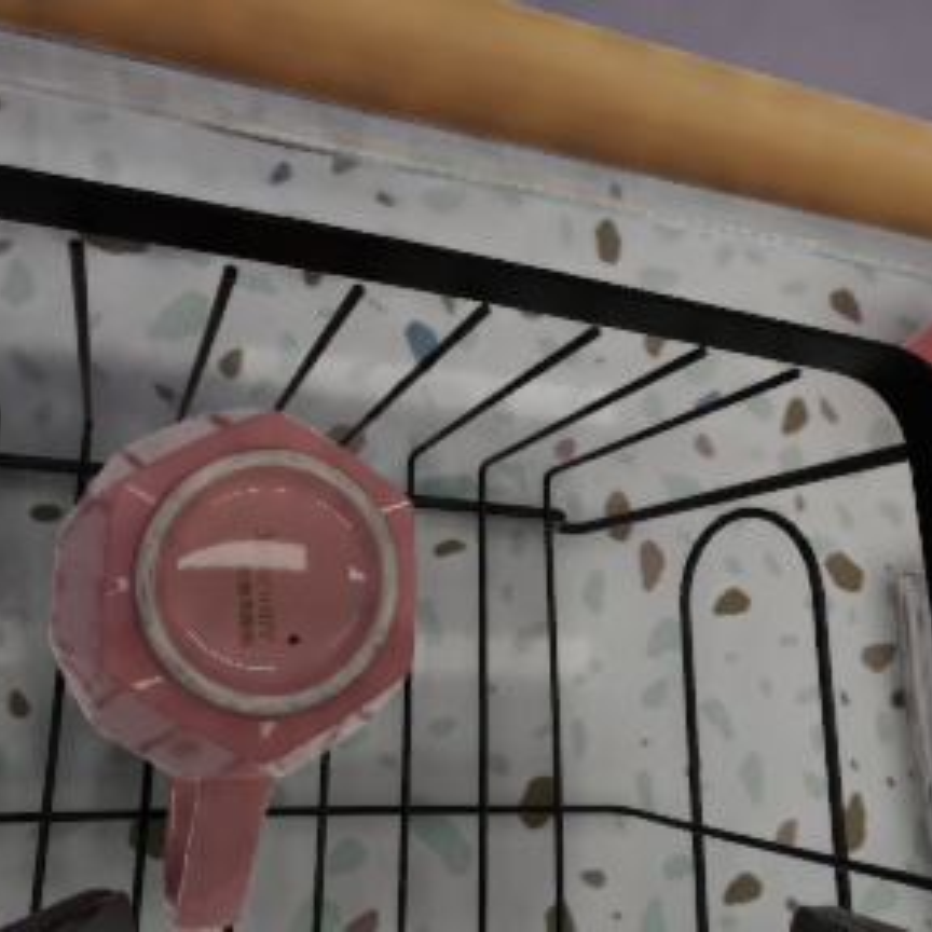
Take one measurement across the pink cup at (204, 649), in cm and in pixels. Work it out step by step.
Physical span: about 6.7 cm
Edge pixels: (55, 547), (339, 742)
Apparent span = sqrt((339 - 55)^2 + (742 - 547)^2) = 345 px
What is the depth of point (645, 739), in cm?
32.5
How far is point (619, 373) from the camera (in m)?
0.357
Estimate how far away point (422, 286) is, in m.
0.170
